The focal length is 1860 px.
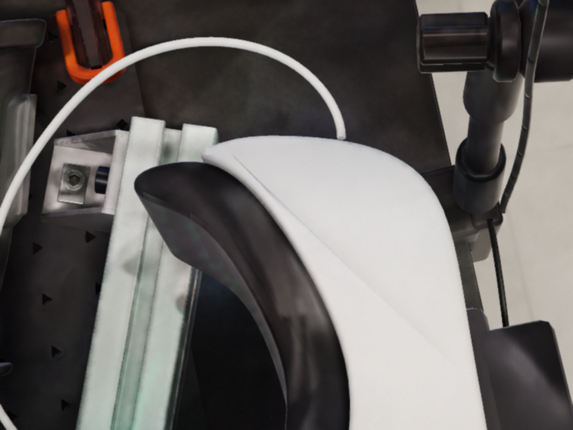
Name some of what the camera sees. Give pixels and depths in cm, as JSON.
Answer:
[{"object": "headset", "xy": [394, 338], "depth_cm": 72.7}]

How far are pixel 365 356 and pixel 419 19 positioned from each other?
0.134 meters

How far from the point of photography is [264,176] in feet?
2.439

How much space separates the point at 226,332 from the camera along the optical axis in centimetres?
87.8

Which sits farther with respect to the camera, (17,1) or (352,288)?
(17,1)

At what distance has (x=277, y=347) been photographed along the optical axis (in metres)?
0.732

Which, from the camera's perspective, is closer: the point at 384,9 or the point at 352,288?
the point at 352,288

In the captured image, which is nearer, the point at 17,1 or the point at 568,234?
the point at 17,1

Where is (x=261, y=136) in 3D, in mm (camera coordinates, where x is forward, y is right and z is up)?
(748, -10, 31)

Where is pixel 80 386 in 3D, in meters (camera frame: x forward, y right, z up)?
(0.861, -0.095, -0.079)

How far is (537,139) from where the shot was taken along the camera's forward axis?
166.3 cm

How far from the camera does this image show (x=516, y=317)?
162.5 cm

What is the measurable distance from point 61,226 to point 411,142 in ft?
0.567

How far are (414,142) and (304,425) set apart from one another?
0.218m

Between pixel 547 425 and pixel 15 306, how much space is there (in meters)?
0.253

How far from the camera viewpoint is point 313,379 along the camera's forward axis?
726 millimetres

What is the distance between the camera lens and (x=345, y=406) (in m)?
0.725

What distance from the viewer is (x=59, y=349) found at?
86.6 cm
